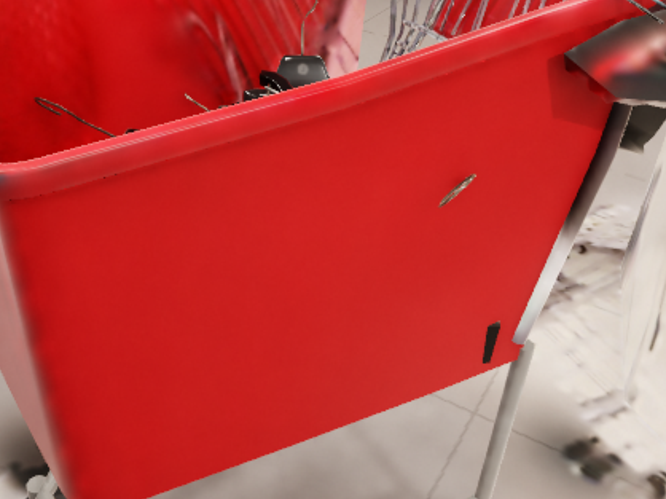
* **camera-to-red shopping cart basket at (333,300) distance:** 32 in
* **lens-to-point at (599,101) distance:** 34 in
* **depth of the point at (335,39):** 46 in
* **the point at (144,142) distance from viewpoint:** 23 in
* **the point at (118,51) distance to camera:** 38 in
